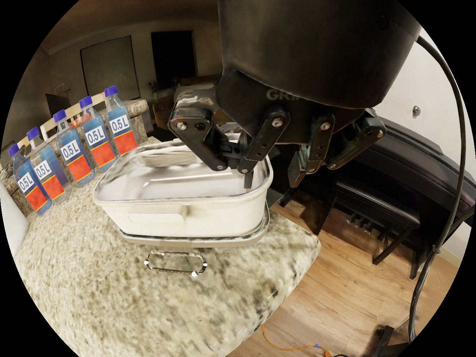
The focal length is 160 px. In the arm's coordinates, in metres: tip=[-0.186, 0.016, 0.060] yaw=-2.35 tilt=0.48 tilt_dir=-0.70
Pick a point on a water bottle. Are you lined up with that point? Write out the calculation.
Water bottle: pixel (123, 137)
Where the gripper would land: (267, 207)
Error right in the picture ~ -0.290 m
Error up in the picture ~ 0.161 m
Picture right, in the arm's axes = (cos(yaw), sin(yaw)) = (cos(-2.35), sin(-2.35)) = (-0.703, -0.711)
Picture up, in the arm's axes = (-sin(yaw), cos(yaw)) = (0.711, -0.703)
Move = error right * picture right + error up * picture up = -0.290 * (-0.703, -0.711) + 0.161 * (0.711, -0.703) = (0.318, 0.093) m
New position = tip + move = (-0.186, 0.016) + (0.318, 0.093) = (0.132, 0.109) m
Length of the move = sqrt(0.318**2 + 0.093**2) = 0.331 m
Lined up (within 0.02 m)? 0.331 >= 0.02, so no
